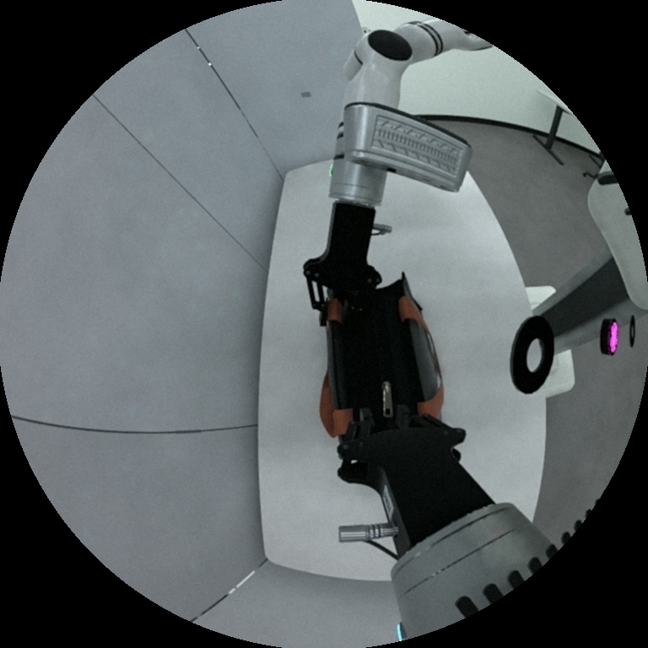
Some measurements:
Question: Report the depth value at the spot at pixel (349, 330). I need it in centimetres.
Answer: About 30.2cm.

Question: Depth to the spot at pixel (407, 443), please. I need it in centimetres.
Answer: About 12.1cm.

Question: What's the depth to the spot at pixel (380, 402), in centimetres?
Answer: About 23.2cm.

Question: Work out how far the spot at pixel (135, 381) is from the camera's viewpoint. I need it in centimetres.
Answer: About 21.1cm.

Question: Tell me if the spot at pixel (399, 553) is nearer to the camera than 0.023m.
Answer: No.

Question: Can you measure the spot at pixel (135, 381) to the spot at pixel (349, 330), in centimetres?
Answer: About 29.9cm.

